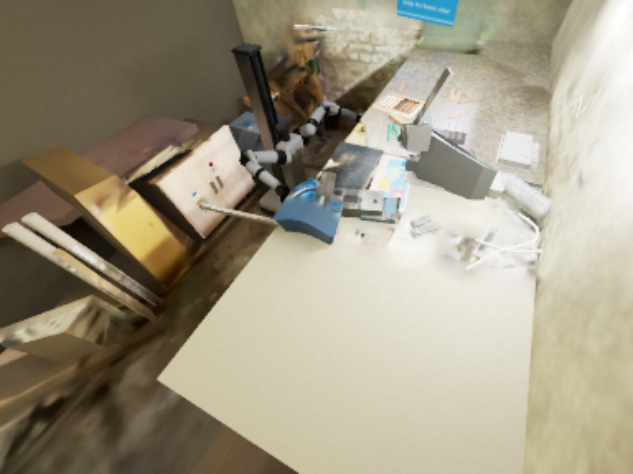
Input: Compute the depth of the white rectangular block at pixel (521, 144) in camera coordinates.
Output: About 1.14 m.
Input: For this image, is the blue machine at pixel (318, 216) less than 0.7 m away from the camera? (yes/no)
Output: no
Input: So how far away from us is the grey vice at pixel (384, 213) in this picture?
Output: The camera is 1.04 m from the grey vice at pixel (384, 213).
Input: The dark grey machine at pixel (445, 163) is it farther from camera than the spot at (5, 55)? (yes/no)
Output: no
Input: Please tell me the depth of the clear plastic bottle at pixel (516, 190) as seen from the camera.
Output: It's about 0.95 m away.
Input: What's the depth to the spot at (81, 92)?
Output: 1.91 m from the camera.
